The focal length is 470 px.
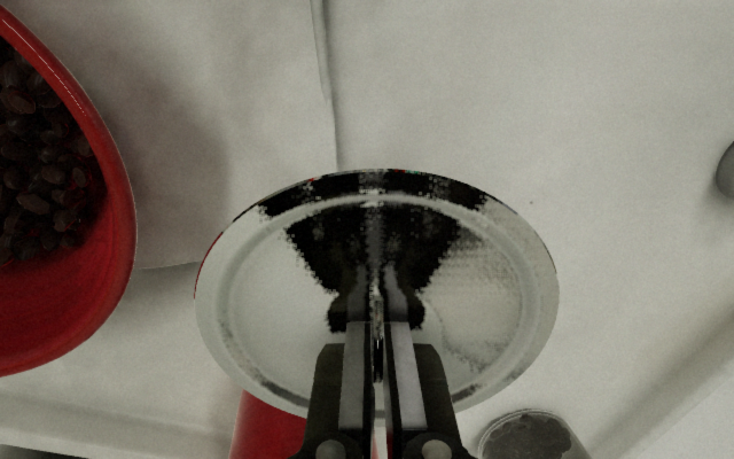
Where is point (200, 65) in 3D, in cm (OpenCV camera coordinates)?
(-6.8, -6.6, 18.9)

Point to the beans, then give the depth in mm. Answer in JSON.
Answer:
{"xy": [29, 205], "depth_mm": 192}

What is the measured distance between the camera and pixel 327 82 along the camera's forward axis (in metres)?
0.197

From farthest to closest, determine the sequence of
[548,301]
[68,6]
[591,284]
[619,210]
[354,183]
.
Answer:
[591,284] → [619,210] → [68,6] → [548,301] → [354,183]

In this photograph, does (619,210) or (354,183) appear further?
(619,210)

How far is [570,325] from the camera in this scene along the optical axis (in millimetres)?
289

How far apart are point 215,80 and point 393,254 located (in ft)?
0.413

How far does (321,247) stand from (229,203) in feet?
0.399

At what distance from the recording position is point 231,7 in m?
0.180

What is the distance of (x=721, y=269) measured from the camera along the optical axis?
27.8cm

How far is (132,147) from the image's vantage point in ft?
0.666

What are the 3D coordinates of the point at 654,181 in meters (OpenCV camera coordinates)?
(0.150, -0.025, 0.243)

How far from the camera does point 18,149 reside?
0.605 ft

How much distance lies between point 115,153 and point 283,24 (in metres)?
0.083

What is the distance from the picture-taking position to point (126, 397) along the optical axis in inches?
11.15

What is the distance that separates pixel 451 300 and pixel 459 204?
2.8 cm

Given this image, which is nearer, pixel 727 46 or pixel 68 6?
pixel 68 6

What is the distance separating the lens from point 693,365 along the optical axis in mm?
306
